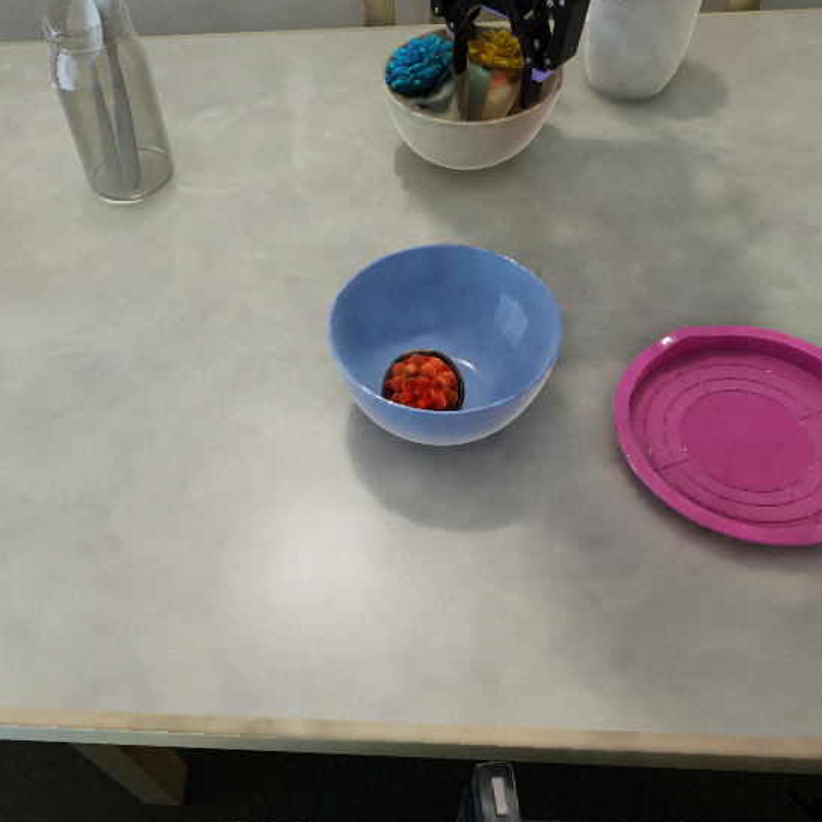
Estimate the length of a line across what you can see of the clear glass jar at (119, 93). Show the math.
Real span ≈ 7.9 cm
Edge pixels: (62, 108), (155, 84)
Span in the image = √((155 − 62)² + (108 − 84)²) = 96 px
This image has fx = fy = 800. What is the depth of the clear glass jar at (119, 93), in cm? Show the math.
Depth = focal length × real span / span in the image = 800 × 7.9 / 96 = 65.8 cm
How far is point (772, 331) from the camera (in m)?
0.565
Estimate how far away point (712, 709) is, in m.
0.441
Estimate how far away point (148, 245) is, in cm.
69.4
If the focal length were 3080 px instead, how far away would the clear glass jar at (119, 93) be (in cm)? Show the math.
Depth = focal length × real span / span in the image = 3080 × 7.9 / 96 = 253.5 cm
